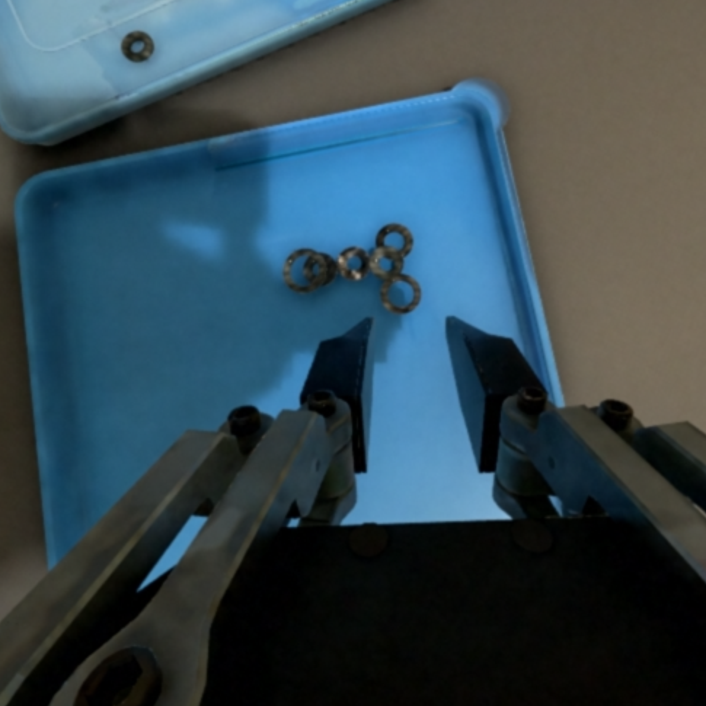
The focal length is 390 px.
### What distance is pixel column 513, row 645 from the camera at? [millimeters]
36

### Which one is more in the foreground, pixel column 495, row 454 or pixel column 451, row 379?
pixel column 495, row 454

### Distance of pixel column 526, row 120 from the lens? [millimeters]
164

### Relative to the camera, is pixel column 415, row 469 nearer than pixel column 655, row 641?
No.

### Checking: how far is pixel column 572, row 25 from my camera right now? [millimeters]
164

